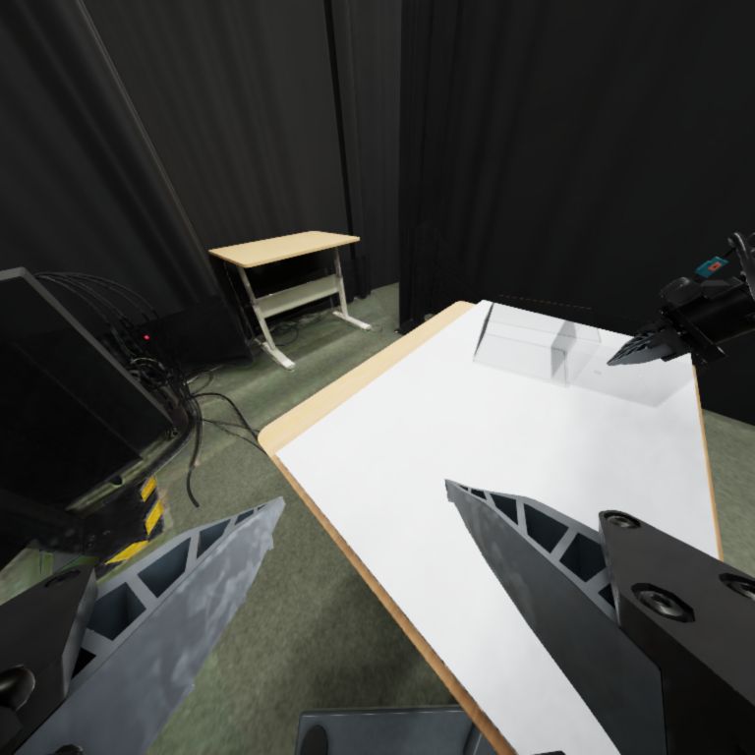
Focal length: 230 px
up-down alignment to the point at <480, 718>, tool frame	23.0 cm down
finger alignment to the point at <379, 541>	1.6 cm right, then 13.4 cm down
depth to the point at <379, 541>	27.8 cm
the point at <321, 500> offset left or right of the fingertips	6.3 cm left
gripper approach distance the point at <480, 718>	8.5 cm
